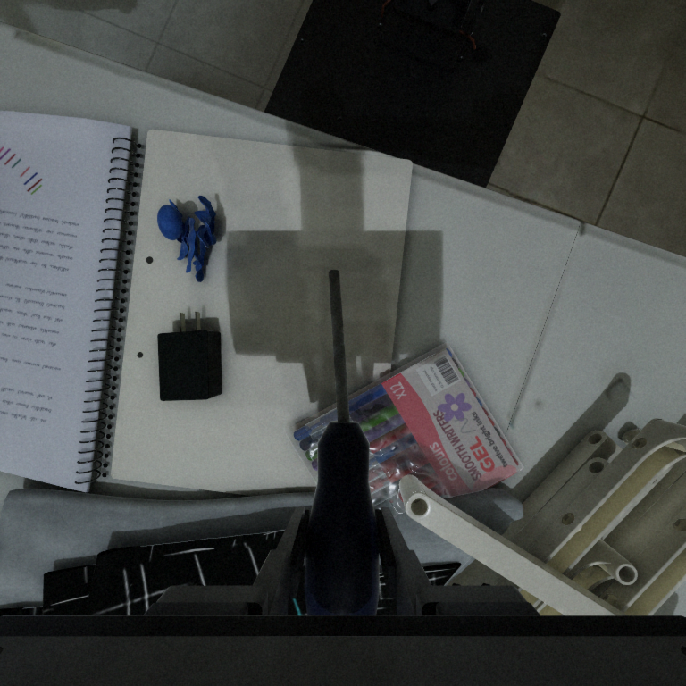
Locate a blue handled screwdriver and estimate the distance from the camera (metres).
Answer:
(338, 579), 0.126 metres

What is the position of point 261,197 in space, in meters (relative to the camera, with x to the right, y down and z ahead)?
(-0.069, -0.122, 0.262)

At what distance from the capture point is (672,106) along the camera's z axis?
1.028m

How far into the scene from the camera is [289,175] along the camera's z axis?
26.1cm

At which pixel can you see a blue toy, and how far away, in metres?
(167, 226), 0.220 metres

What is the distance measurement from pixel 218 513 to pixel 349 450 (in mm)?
176

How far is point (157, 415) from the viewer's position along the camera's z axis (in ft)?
0.864

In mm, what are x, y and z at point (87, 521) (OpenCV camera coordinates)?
(-200, 140, 245)

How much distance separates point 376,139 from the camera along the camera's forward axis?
666 millimetres

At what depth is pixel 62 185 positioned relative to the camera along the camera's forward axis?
0.257 m

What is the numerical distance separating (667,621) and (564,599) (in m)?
0.175

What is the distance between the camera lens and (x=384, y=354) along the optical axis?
260 millimetres

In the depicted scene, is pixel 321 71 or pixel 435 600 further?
pixel 321 71

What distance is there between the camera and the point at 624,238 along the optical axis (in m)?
0.262

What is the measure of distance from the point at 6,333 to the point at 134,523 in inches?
7.40

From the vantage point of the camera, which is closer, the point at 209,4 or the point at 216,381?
the point at 216,381

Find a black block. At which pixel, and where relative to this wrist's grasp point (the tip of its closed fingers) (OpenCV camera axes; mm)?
(177, 358), offset (-126, -78, 80)

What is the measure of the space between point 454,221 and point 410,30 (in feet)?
2.215

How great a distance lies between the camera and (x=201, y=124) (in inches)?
10.56

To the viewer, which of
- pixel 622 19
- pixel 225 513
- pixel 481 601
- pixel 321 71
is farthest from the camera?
pixel 622 19
